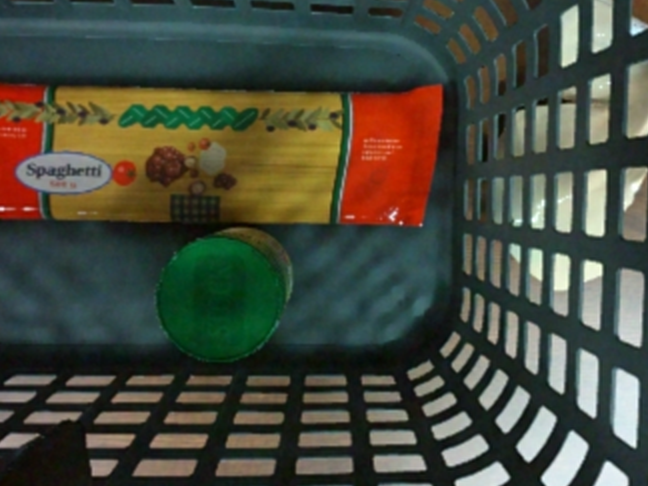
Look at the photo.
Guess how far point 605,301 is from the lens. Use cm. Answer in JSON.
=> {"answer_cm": 18.8}
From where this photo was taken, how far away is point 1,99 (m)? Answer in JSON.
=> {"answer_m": 0.338}
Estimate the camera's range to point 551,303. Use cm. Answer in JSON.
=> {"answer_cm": 22.8}
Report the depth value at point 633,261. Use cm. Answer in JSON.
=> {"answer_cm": 17.3}
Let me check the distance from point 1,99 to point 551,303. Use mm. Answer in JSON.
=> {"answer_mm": 341}
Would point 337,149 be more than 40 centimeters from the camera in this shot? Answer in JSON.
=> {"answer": false}
